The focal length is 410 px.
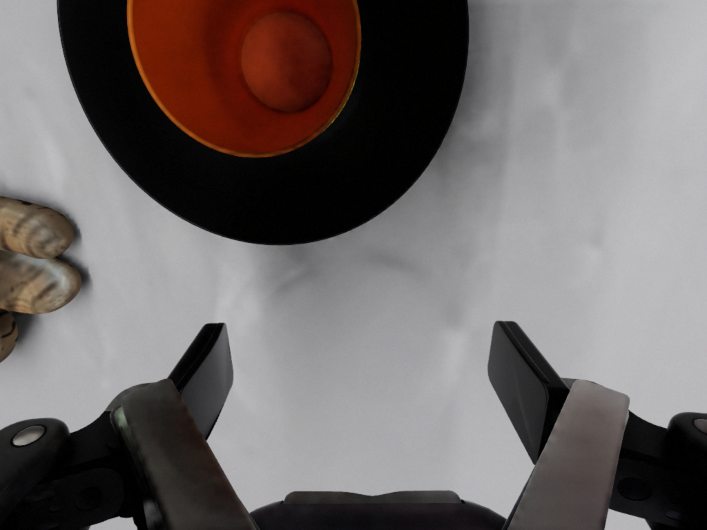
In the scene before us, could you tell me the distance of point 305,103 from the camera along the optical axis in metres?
0.221

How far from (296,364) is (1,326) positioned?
7.56 inches

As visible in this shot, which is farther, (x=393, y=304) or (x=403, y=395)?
(x=403, y=395)

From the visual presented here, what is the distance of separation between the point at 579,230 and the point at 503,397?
0.642ft

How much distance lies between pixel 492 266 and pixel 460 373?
89mm

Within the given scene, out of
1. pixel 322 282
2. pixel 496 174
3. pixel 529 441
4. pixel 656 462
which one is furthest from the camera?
pixel 322 282

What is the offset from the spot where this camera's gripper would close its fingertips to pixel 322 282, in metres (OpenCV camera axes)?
(-0.024, -0.009, 0.145)

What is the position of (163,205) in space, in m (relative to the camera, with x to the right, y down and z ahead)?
(-0.091, -0.029, 0.197)

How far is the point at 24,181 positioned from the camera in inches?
10.32

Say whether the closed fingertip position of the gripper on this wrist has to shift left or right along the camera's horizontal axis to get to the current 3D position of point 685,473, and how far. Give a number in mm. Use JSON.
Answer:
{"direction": "right", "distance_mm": 60}

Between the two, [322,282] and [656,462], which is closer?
[656,462]

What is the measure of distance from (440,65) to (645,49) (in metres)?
0.134

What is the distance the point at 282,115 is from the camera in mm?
216

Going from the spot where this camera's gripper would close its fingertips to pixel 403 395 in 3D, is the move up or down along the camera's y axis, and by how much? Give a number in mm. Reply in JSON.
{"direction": "down", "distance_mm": 81}

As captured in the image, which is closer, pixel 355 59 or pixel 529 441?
pixel 529 441

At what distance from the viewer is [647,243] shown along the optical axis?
27.5 centimetres

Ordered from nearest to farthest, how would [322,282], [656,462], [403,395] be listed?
[656,462], [322,282], [403,395]

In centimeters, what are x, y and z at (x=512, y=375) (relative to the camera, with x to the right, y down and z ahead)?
(4.4, 3.1, 11.3)

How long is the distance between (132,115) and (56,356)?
0.691 ft

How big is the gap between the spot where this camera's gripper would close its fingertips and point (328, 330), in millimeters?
162

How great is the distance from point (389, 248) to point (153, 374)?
20.6 cm

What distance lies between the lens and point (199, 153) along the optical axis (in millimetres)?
232

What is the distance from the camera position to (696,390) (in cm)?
31.9

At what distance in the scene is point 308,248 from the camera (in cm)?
27.8

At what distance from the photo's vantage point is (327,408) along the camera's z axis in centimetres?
32.7

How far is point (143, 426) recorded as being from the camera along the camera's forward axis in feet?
0.231

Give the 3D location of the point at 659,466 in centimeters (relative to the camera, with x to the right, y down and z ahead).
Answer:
(5.9, 3.9, 7.9)
